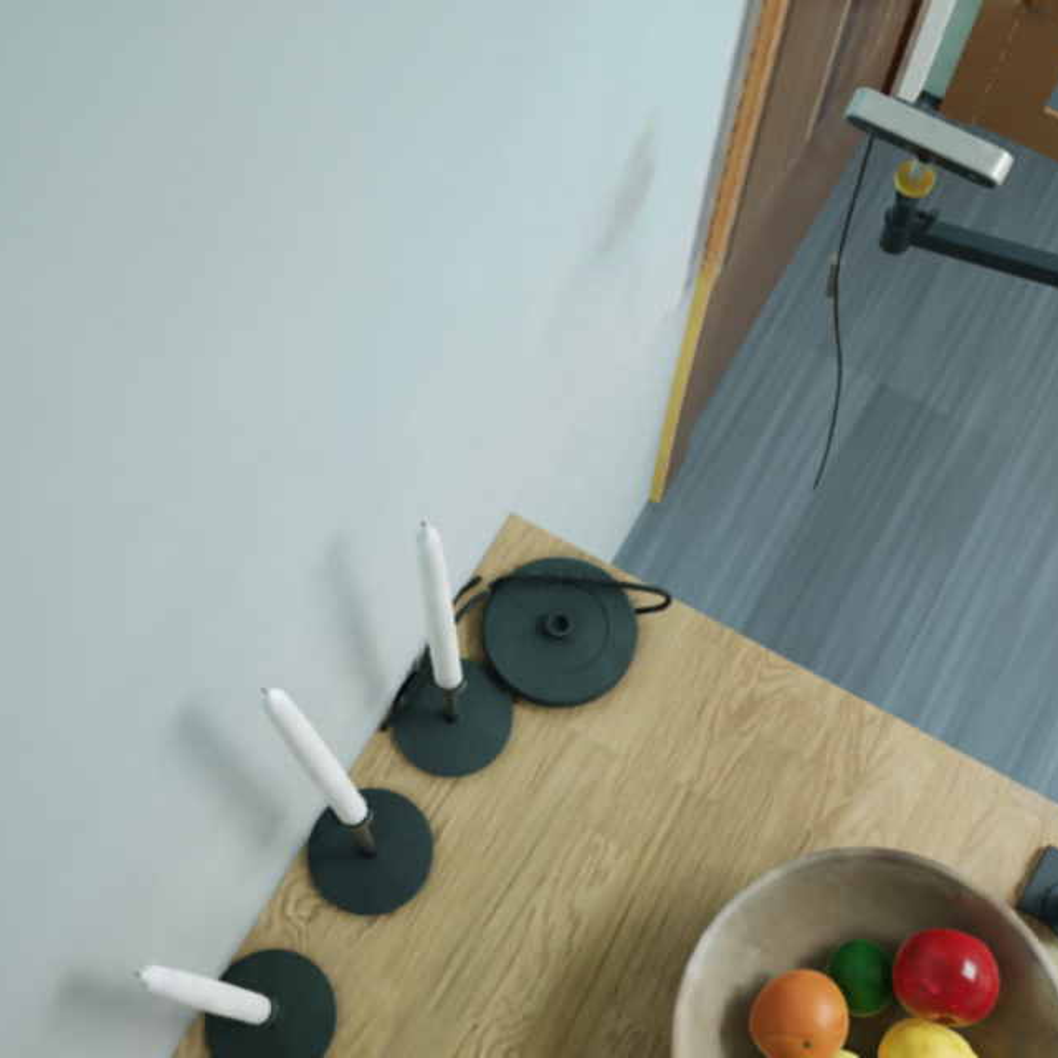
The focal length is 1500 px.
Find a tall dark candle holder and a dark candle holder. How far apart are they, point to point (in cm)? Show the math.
Tall dark candle holder: at (394, 847), depth ≈ 131.5 cm
Dark candle holder: at (443, 733), depth ≈ 135.3 cm
Offset in the image plane ≈ 10.3 cm
Depth offset = 135.3 - 131.5 = 3.8 cm
Total distance = √(offset in the image plane² + depth offset²) = √(10.3² + 3.8²) = 11.0 cm
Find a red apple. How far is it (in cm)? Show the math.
Location: (934, 966)
Edge pixels: (892, 977), (998, 977)
Size in pixels = 998 - 892 = 106 px
Real size ≈ 8.1 cm
Distance from the camera = focal length × real size / size in pixels = 1500 × 8.1 / 106 = 114.6 cm
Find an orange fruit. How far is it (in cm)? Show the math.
Location: (792, 1014)
Edge pixels: (750, 1014), (848, 1014)
Size in pixels = 848 - 750 = 98 px
Real size ≈ 7.7 cm
Distance from the camera = focal length × real size / size in pixels = 1500 × 7.7 / 98 = 117.9 cm
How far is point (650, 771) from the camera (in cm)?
135.0
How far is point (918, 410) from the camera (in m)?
2.406
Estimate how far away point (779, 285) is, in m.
2.487
